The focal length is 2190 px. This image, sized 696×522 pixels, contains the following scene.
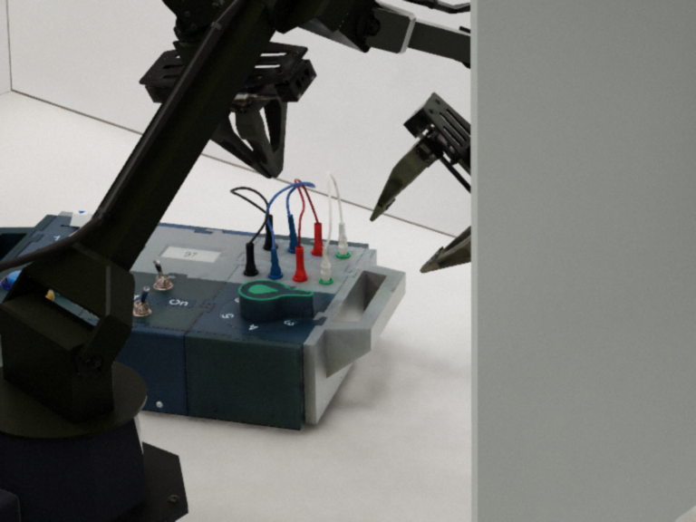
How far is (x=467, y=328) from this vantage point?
2.010 meters

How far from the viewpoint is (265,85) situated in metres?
1.789

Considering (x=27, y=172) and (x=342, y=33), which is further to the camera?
(x=27, y=172)

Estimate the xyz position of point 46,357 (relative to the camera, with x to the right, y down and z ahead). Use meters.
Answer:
(-0.204, 0.065, 1.481)

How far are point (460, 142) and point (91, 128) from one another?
0.769 meters

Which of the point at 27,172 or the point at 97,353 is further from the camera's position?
the point at 27,172

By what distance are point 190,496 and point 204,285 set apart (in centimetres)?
23.7

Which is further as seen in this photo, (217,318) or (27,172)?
(27,172)

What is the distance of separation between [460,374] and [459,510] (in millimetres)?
230

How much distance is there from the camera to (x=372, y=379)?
6.301 feet

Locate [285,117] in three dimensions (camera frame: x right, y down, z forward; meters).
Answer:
(-0.052, -0.120, 1.819)

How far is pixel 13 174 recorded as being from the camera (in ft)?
7.736

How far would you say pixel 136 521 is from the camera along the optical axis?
4.947 ft

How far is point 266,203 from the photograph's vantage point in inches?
75.09

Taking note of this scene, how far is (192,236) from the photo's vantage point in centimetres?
200.8

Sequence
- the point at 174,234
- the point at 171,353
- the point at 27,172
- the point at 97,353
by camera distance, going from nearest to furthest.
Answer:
the point at 97,353, the point at 171,353, the point at 174,234, the point at 27,172

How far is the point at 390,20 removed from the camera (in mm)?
1541

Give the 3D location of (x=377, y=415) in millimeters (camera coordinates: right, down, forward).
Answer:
(25, 132, 1860)

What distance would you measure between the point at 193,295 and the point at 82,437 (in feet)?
1.431

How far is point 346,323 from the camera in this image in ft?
6.042

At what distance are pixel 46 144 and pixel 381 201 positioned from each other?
685 millimetres

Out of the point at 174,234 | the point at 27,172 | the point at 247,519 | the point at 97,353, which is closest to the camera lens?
the point at 97,353

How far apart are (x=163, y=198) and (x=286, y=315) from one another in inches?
14.62
